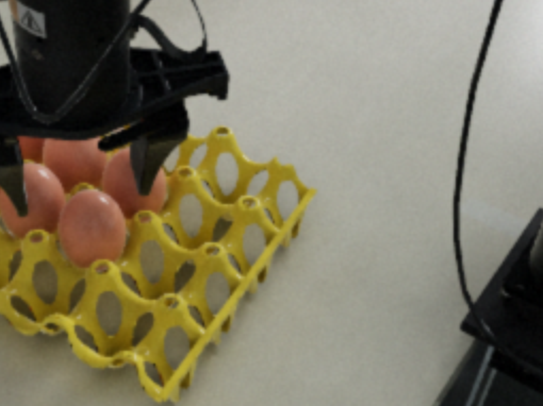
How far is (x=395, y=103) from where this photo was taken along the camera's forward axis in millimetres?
761

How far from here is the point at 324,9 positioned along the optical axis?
33.47 inches

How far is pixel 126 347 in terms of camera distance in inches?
22.31

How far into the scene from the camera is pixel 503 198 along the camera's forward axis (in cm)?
69.1

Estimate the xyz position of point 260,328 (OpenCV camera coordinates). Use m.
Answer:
(-0.007, 0.079, 0.593)

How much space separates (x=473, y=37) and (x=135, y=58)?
411 mm

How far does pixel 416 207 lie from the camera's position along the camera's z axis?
2.228ft

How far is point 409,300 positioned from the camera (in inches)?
24.31

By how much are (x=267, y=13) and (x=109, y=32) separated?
42.3cm

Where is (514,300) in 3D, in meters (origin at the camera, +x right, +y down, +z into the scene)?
(0.144, 0.059, 0.579)

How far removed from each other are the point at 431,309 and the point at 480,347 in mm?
509

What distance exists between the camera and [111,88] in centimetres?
46.3

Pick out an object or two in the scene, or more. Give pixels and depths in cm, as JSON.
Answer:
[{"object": "yellow egg tray", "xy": [192, 247], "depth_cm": 63.0}]

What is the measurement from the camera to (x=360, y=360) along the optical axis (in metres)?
0.58

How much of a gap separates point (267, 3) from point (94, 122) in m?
0.41
